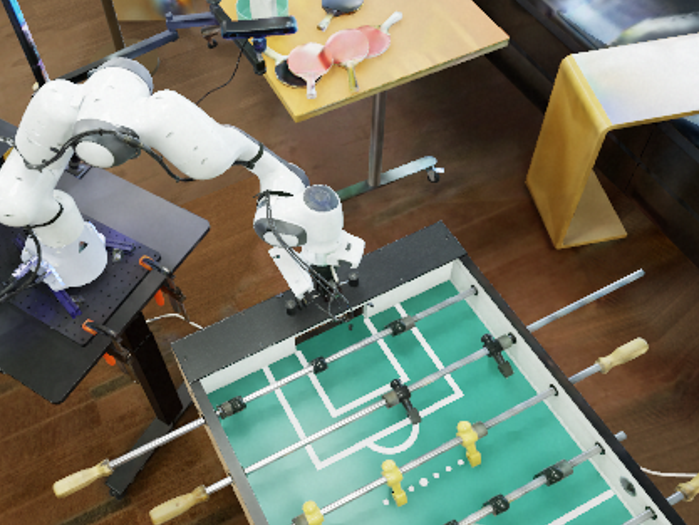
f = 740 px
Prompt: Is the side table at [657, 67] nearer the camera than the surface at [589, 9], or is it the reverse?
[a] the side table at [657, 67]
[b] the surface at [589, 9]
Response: [a] the side table at [657, 67]

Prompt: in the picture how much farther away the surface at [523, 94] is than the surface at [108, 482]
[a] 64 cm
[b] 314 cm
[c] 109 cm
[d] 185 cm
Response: [c] 109 cm

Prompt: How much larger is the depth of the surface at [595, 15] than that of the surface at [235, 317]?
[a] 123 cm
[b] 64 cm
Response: [a] 123 cm

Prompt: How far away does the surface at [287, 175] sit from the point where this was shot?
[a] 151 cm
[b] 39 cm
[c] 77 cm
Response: [a] 151 cm

